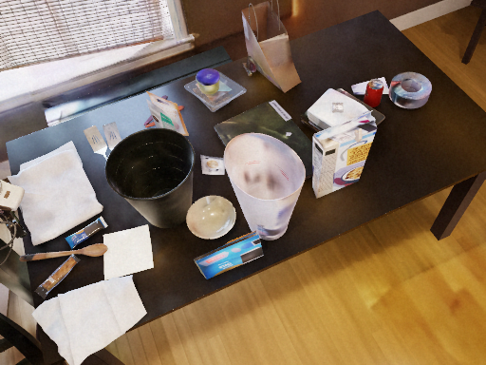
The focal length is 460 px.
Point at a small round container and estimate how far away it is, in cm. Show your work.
Pixel: (204, 77)
Endpoints: (195, 76), (219, 76)
Size in the image = 219 - 195 = 24 px
Physical size ≈ 9.8 cm
Depth = focal length · physical size / size in the image = 460 · 9.8 / 24 = 187.8 cm
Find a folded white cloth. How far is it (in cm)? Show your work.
Pixel: (66, 320)
Endpoints: (52, 339), (133, 283)
Size in the image = √((133 - 52)² + (339 - 283)²) = 98 px
Physical size ≈ 28.4 cm
Depth = focal length · physical size / size in the image = 460 · 28.4 / 98 = 133.3 cm
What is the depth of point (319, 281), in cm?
220.6
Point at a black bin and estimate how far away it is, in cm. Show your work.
Pixel: (149, 152)
Endpoints: (145, 218), (153, 128)
Size in the image = √((153 - 145)² + (218 - 128)²) = 90 px
Physical size ≈ 29.1 cm
Depth = focal length · physical size / size in the image = 460 · 29.1 / 90 = 148.7 cm
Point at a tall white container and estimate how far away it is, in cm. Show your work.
Pixel: (268, 168)
Endpoints: (251, 133), (287, 224)
Size in the image = √((287 - 251)² + (224 - 133)²) = 98 px
Physical size ≈ 30.1 cm
Depth = focal length · physical size / size in the image = 460 · 30.1 / 98 = 141.3 cm
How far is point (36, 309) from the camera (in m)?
1.416
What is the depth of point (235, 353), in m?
2.049
